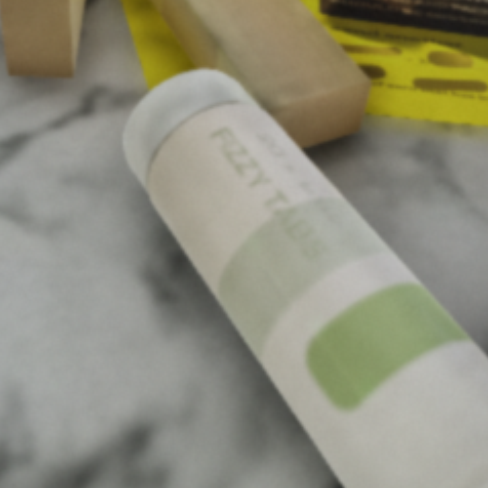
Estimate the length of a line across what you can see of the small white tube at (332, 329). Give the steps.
Actual size ≈ 2.6 cm
Opposite edges: (273, 383), (405, 265)
Size in the image = sqrt((405 - 273)^2 + (383 - 265)^2) = 177 px
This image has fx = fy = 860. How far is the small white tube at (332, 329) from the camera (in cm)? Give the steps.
Distance from the camera = focal length * actual size / size in the image = 860 * 2.6 / 177 = 12.6 cm
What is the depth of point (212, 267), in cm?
13.8
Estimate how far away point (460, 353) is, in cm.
11.7
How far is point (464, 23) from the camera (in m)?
0.225
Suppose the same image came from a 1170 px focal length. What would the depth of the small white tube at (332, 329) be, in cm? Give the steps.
Distance from the camera = focal length * actual size / size in the image = 1170 * 2.6 / 177 = 17.2 cm
